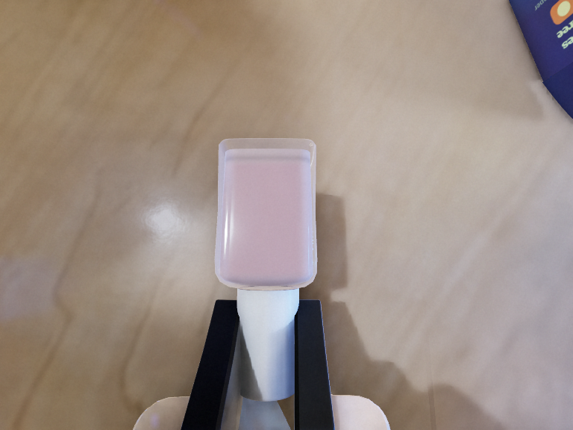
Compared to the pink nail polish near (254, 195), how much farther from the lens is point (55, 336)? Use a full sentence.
The offset in depth of point (55, 336) relative to the pink nail polish near (254, 195) is 38 mm.
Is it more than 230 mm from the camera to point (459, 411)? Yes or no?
no
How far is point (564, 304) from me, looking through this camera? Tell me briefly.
The z-distance from the camera to point (564, 304) is 124 mm.
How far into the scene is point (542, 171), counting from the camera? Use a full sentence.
From where the picture was taken, point (542, 171) is about 131 mm away.
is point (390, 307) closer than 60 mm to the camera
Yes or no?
no
